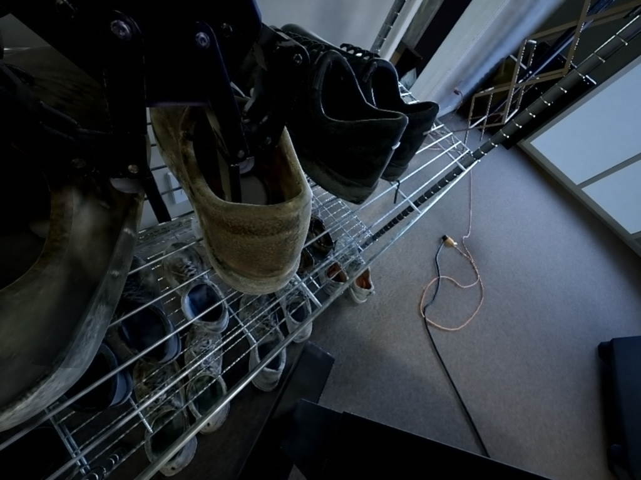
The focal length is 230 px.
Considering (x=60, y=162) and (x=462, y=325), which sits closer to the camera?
(x=60, y=162)

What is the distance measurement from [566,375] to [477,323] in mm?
600

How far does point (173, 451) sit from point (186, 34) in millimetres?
224

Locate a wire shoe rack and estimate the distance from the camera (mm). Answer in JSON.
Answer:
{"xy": [583, 70], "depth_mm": 388}

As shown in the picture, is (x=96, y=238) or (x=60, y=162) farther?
(x=96, y=238)

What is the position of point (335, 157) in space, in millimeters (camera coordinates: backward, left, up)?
(-265, -18, 96)

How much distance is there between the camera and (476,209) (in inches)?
64.81

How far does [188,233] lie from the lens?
750 mm

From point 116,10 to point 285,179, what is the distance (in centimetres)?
14.9

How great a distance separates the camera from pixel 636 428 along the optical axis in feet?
3.27

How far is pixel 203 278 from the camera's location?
1.695 feet

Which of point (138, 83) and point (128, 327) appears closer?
point (138, 83)

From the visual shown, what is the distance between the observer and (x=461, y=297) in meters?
1.15

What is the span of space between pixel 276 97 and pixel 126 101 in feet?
0.23

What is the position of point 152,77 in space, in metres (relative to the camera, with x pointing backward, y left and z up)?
(-0.095, 0.071, 0.068)

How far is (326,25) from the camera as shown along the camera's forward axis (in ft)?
1.66

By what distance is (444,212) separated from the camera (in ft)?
4.80

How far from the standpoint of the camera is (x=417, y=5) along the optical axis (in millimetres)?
659
